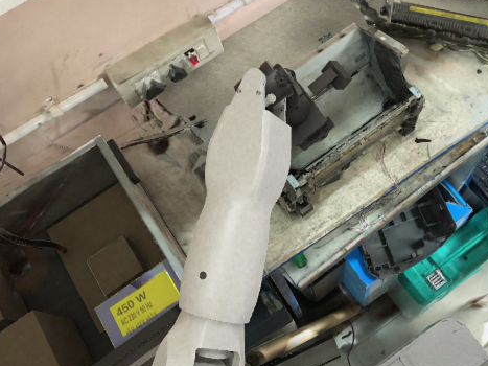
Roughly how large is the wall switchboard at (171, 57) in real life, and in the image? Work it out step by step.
True size ≈ 22.7 cm
Edges: (118, 90), (217, 30)
Apparent size = √((217 − 118)² + (90 − 30)²) = 116 px
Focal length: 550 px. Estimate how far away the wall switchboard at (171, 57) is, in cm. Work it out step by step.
Depth = focal length × true size / apparent size = 550 × 22.7 / 116 = 107.6 cm
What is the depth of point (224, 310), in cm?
69.2
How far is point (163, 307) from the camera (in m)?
0.84
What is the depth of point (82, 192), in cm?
107.7
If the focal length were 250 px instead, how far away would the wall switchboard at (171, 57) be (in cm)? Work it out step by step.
Depth = focal length × true size / apparent size = 250 × 22.7 / 116 = 48.9 cm
